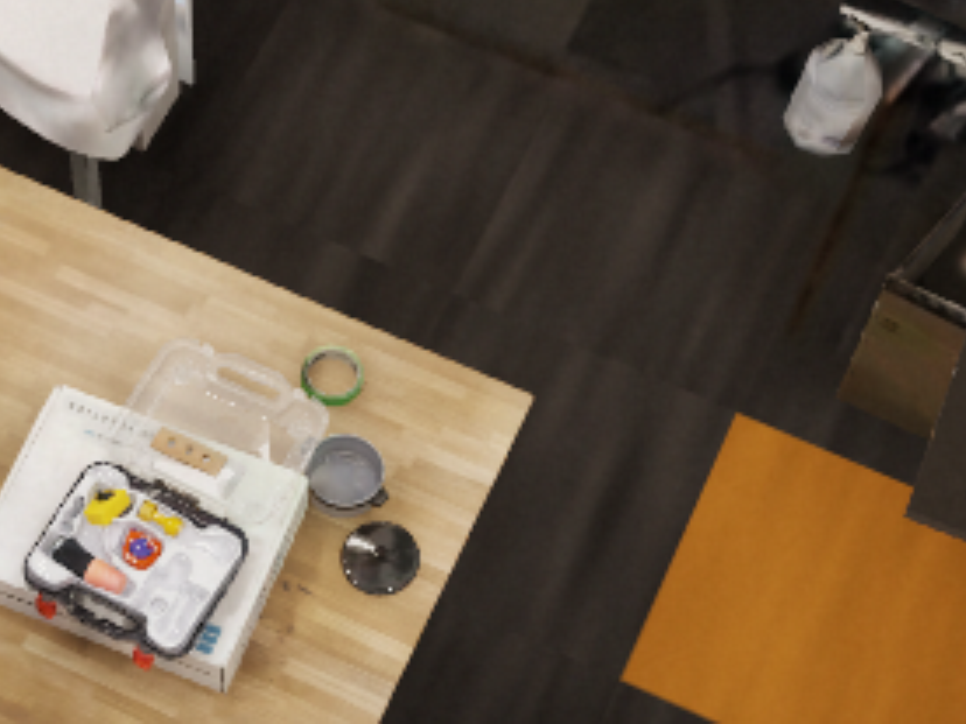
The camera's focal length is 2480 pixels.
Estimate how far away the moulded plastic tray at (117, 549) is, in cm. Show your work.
True size ~ 26.9 cm
Opposite edges: (56, 515), (212, 603)
Size in the image = sqrt((212 - 56)**2 + (603 - 515)**2) = 179 px
Distance from the camera = focal length * true size / size in the image = 2480 * 26.9 / 179 = 372.7 cm
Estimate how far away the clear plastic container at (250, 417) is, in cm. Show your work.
True size ~ 50.0 cm
Opposite edges: (92, 629), (258, 363)
Size in the image = sqrt((258 - 92)**2 + (629 - 363)**2) = 314 px
Distance from the camera = focal length * true size / size in the image = 2480 * 50.0 / 314 = 394.9 cm
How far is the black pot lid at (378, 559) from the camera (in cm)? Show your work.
True size ~ 12.4 cm
Opposite edges: (339, 559), (420, 559)
Size in the image = 420 - 339 = 81 px
Distance from the camera = focal length * true size / size in the image = 2480 * 12.4 / 81 = 379.7 cm
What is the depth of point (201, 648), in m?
3.635
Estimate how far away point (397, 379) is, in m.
3.995
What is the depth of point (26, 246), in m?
4.101
